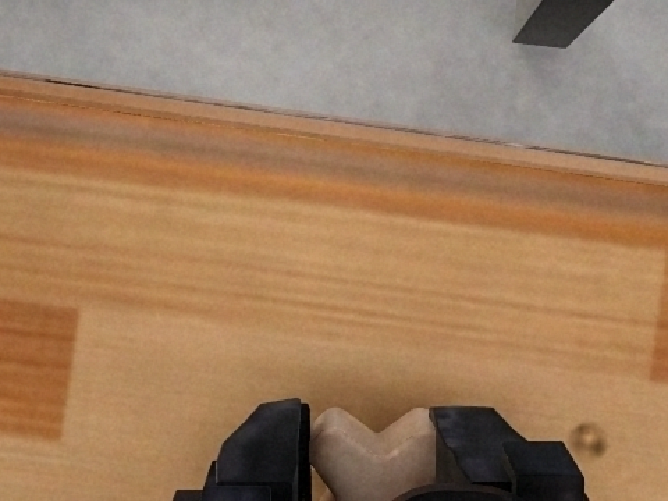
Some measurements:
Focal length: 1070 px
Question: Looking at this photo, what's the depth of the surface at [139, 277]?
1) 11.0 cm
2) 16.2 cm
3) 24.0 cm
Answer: 3

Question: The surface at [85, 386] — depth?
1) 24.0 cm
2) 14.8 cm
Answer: 1

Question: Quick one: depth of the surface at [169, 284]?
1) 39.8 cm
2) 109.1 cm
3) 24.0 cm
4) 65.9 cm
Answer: 3

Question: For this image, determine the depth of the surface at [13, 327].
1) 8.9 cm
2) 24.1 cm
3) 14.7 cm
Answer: 2

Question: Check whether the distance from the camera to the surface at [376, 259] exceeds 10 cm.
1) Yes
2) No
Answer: 1

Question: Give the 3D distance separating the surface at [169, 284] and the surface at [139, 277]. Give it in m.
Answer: 0.007 m

